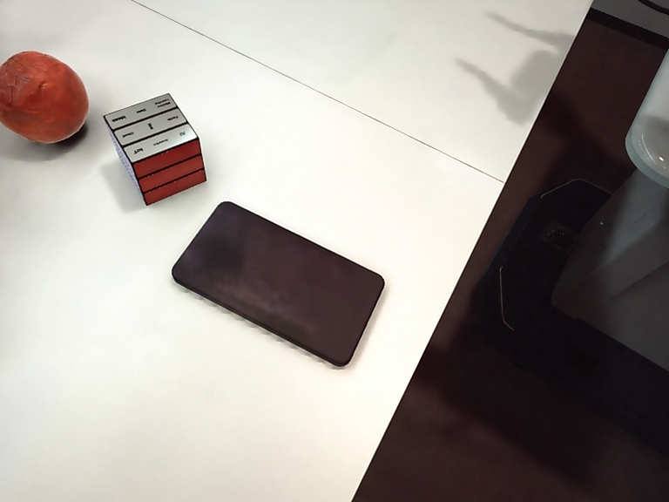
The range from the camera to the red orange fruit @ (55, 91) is 16.4 inches.
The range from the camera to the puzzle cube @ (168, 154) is 16.0 inches.
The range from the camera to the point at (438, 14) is 24.4 inches.
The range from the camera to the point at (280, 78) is 21.1 inches.
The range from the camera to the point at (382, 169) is 19.3 inches.
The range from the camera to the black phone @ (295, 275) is 16.2 inches.
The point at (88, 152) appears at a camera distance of 18.2 inches.
